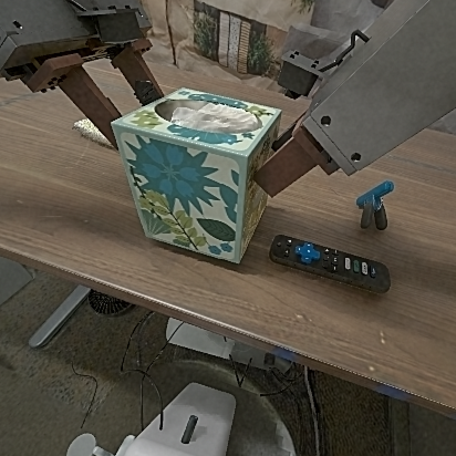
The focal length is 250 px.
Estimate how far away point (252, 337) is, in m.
0.23
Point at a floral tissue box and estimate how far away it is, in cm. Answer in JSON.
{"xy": [208, 213], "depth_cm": 22.7}
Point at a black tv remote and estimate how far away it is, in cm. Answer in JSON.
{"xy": [338, 269], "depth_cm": 27.5}
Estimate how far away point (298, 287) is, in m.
0.28
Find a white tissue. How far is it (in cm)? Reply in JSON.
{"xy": [232, 123], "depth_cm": 21.5}
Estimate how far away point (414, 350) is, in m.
0.24
